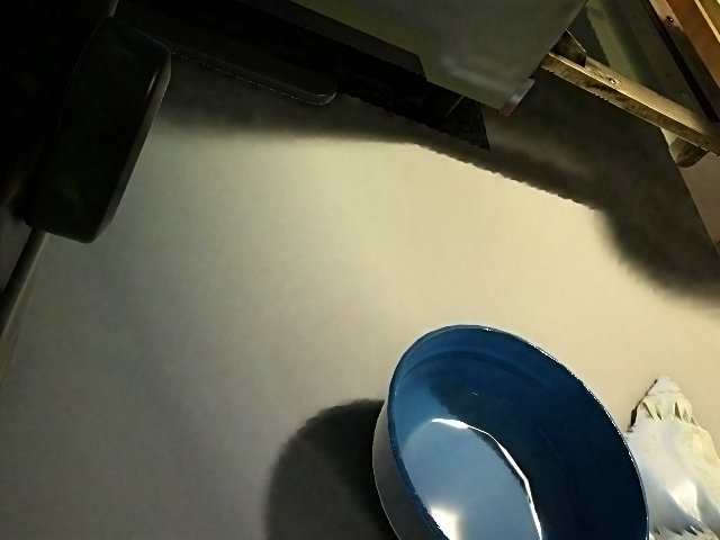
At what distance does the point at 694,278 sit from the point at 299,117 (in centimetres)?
28.9

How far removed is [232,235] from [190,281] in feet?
0.12

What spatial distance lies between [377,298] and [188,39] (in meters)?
0.17

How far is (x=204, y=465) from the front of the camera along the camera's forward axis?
0.29 m

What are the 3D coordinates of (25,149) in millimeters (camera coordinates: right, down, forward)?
(-51, -19, 126)

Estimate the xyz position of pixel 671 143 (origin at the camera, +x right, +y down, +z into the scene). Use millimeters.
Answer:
(233, -95, 617)

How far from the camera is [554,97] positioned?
0.63 meters

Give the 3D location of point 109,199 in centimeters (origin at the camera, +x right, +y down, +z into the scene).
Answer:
(-4.3, -1.2, 14.2)

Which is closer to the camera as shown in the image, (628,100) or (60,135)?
(60,135)

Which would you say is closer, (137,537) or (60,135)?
(60,135)

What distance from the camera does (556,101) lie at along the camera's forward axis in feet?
2.04

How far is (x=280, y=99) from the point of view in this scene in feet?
1.50

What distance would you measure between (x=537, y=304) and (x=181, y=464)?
0.757 feet

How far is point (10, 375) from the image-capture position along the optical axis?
0.922 ft

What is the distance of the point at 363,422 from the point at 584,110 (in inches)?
15.33

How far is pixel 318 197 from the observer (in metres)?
0.42

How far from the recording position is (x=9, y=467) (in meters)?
0.26

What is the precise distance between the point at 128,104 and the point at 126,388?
18.1 centimetres

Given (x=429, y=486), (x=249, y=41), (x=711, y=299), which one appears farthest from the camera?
(x=711, y=299)

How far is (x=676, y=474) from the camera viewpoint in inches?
14.95

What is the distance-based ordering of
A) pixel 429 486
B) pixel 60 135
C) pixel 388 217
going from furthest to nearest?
pixel 388 217
pixel 429 486
pixel 60 135

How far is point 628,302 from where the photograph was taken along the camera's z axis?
49.4 centimetres
